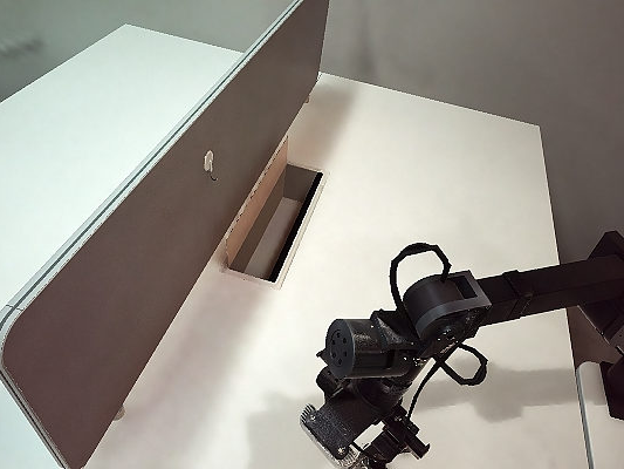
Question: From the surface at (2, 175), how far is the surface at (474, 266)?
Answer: 102.8 cm

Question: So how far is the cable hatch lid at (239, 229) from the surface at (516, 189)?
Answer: 73.8 cm

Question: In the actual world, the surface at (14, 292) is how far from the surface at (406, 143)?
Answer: 98.3 cm

